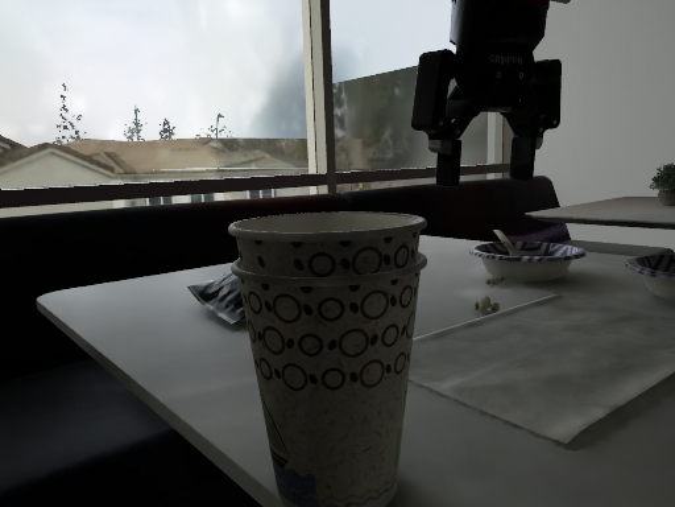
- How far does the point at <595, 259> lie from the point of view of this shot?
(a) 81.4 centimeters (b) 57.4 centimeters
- (a)
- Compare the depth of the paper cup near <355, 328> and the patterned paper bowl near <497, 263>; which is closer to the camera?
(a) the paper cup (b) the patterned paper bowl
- (a)
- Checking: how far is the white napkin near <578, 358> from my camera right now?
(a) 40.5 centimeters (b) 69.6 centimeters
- (a)
